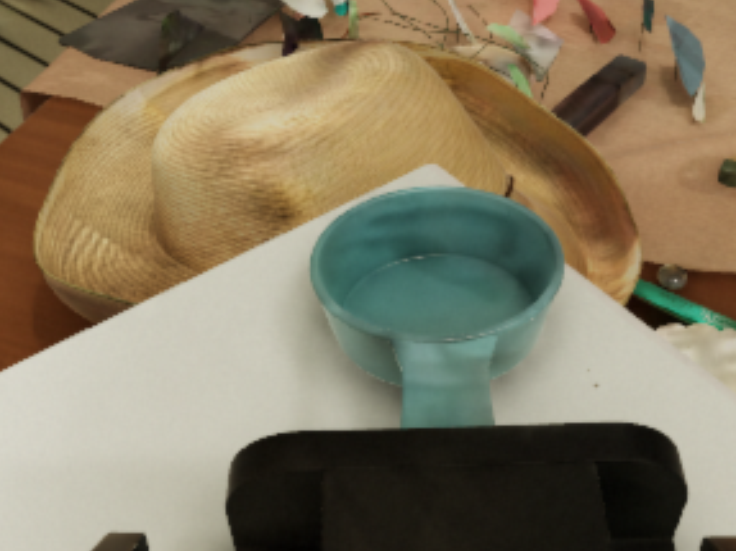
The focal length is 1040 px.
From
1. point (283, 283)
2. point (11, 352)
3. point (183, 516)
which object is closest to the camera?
point (183, 516)

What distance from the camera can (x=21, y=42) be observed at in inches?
58.51

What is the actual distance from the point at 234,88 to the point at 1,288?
0.191 meters

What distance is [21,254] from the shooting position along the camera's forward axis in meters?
0.646

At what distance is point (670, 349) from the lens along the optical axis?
0.302m

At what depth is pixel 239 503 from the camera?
0.230m

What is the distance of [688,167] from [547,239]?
39.4cm

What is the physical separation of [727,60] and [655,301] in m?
0.288

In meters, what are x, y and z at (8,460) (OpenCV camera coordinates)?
(-0.097, 0.049, 0.283)

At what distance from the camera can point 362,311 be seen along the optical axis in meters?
0.313

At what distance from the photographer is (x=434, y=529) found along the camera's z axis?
8.27 inches

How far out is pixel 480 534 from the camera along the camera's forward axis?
0.209 m

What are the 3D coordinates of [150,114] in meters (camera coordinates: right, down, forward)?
(-0.147, -0.109, 0.692)

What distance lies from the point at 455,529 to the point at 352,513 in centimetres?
2.1

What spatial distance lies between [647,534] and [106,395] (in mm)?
151

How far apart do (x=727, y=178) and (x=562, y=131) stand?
0.122m

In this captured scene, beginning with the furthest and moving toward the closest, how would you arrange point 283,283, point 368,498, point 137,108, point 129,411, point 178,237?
point 137,108 > point 178,237 > point 283,283 > point 129,411 > point 368,498

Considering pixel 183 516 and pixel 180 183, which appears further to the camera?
pixel 180 183

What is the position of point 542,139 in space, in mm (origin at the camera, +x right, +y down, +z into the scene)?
(106, -83, 625)

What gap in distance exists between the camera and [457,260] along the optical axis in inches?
12.96

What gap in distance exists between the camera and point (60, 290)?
0.529 meters

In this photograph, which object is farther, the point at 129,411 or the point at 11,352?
the point at 11,352

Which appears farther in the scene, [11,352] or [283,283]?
[11,352]
